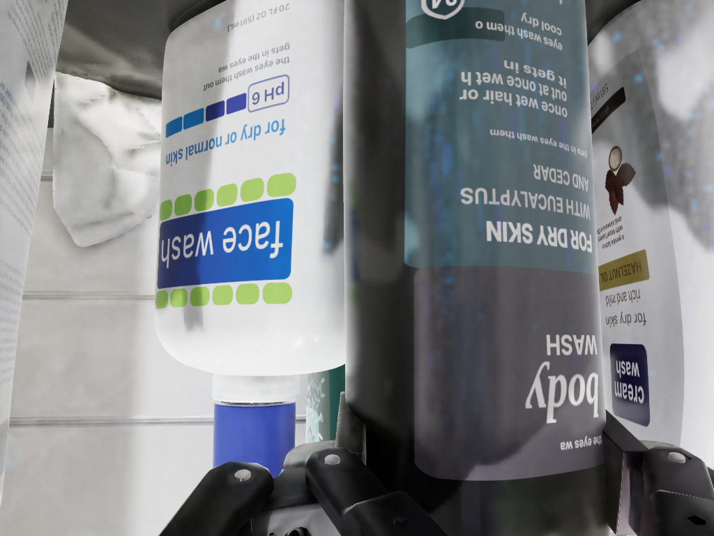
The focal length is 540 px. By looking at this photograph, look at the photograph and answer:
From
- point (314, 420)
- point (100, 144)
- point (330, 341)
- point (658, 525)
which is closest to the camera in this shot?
point (658, 525)

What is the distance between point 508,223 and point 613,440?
5.8 centimetres

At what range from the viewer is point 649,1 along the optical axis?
0.661 ft

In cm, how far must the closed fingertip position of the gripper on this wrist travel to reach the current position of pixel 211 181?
11.9

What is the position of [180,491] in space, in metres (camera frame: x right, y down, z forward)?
(-0.104, 0.132, 0.317)

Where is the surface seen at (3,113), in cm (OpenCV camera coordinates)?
(-7.6, -3.3, 11.6)

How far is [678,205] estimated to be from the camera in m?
0.183

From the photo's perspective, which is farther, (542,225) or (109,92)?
(109,92)

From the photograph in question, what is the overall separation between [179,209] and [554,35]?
0.143 m

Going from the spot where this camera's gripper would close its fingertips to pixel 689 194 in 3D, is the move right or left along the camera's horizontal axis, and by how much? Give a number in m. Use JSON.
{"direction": "right", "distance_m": 0.080}

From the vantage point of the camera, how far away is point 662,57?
19.2cm

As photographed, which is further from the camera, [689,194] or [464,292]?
[689,194]

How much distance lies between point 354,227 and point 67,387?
0.255 meters

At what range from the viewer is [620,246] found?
22.2cm

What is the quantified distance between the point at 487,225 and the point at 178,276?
0.419 feet

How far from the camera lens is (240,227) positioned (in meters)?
0.185

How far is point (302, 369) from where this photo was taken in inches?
7.14

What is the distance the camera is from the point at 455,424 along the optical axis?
118 millimetres

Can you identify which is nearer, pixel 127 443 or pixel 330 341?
pixel 330 341

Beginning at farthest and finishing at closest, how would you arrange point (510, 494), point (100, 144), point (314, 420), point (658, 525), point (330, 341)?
1. point (100, 144)
2. point (314, 420)
3. point (330, 341)
4. point (510, 494)
5. point (658, 525)

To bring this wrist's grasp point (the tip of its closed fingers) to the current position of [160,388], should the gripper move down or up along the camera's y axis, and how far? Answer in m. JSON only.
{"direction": "down", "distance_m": 0.026}

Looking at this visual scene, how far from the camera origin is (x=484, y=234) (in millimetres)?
122

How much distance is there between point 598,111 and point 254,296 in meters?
0.167

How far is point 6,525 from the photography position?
306 millimetres

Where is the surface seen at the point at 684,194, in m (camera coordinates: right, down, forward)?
(0.111, -0.025, 0.182)

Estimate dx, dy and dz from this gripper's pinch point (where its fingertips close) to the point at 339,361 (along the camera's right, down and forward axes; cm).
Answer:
(-3.7, -1.3, 2.1)

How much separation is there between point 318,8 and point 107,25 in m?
0.103
